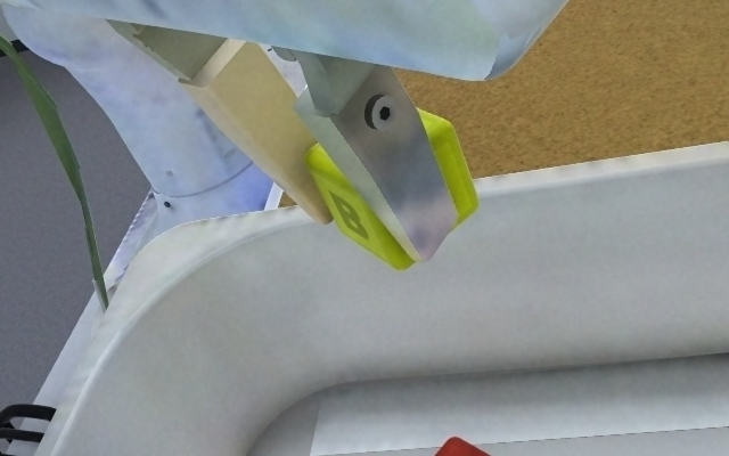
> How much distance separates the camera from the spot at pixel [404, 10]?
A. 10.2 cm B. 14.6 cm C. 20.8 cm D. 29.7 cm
A
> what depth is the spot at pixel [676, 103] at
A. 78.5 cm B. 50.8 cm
B
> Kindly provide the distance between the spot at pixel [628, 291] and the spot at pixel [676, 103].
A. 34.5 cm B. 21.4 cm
B
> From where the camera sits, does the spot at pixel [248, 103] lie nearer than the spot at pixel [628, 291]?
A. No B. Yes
B
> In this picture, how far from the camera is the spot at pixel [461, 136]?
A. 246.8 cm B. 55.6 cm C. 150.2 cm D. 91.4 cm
B
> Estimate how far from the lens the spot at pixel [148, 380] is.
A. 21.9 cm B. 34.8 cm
B
